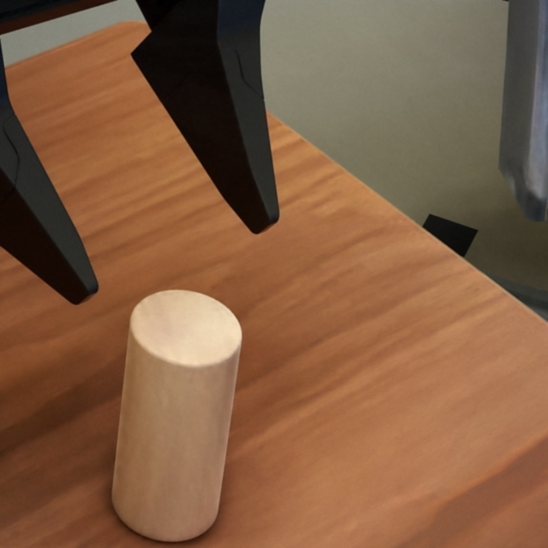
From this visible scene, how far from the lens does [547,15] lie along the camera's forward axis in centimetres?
125.5

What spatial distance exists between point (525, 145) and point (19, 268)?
0.658m

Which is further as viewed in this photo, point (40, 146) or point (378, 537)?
point (40, 146)

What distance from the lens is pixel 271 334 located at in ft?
2.317

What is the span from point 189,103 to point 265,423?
0.105m

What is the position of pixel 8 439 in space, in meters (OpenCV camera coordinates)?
(-0.078, 0.049, 0.650)

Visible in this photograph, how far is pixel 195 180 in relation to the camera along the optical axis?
0.759 metres

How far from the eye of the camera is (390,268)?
29.22 inches

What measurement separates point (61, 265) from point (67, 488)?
8.8 cm

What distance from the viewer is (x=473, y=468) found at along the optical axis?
2.219 ft

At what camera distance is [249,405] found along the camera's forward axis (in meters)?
0.679

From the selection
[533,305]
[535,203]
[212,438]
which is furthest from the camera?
[533,305]

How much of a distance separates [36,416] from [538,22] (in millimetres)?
672

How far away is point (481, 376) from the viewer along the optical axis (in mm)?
709

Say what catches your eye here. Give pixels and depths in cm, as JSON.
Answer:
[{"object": "wooden cylinder", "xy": [196, 397], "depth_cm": 60.5}]

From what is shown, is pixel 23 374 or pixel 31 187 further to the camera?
pixel 23 374

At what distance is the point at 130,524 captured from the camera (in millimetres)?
630

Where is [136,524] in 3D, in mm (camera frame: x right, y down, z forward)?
(-39, 71, 628)
